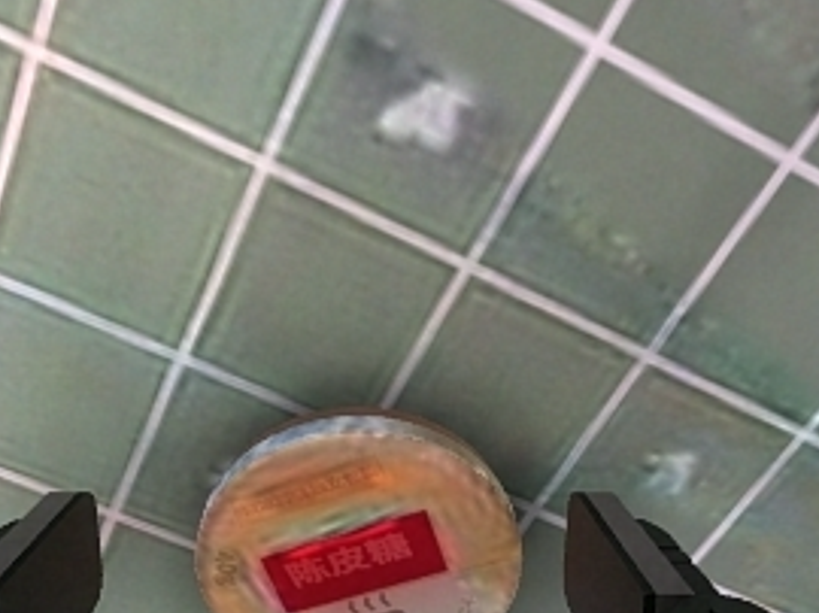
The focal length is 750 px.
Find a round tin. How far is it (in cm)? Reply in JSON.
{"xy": [429, 532], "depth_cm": 18.0}
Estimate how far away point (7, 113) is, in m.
0.15
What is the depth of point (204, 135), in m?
0.15
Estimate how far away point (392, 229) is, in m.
0.16
